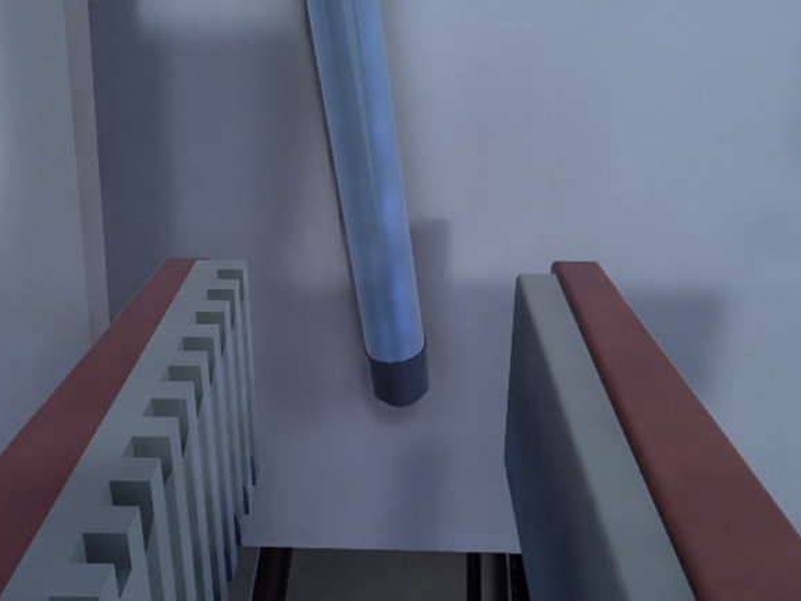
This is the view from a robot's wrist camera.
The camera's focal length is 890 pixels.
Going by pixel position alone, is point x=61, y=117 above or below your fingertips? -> In the image, point x=61, y=117 is above the fingertips.
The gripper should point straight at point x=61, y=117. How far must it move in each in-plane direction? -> You'd go 2.6 cm left and 2.0 cm up.
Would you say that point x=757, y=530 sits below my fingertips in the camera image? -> Yes.
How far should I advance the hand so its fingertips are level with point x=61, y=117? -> Close to 0.6 cm.
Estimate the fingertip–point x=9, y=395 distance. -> The gap is 3.8 cm.
